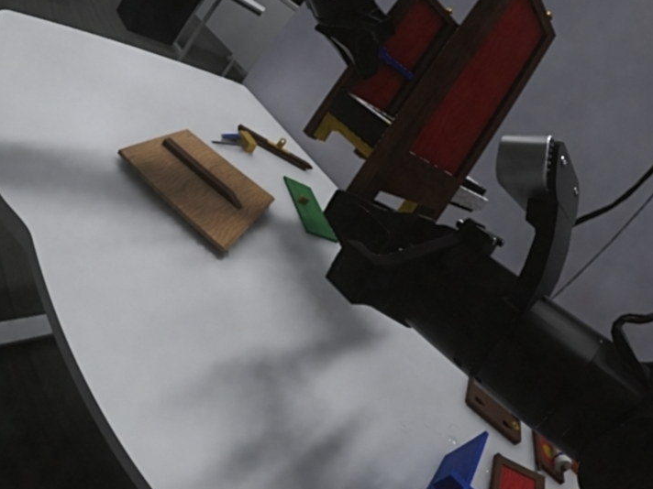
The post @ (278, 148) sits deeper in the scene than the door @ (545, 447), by 21 cm.
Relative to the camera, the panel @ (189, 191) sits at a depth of 38 cm.
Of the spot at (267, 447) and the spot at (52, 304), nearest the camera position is the spot at (52, 304).
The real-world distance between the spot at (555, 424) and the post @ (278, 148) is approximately 60 cm.
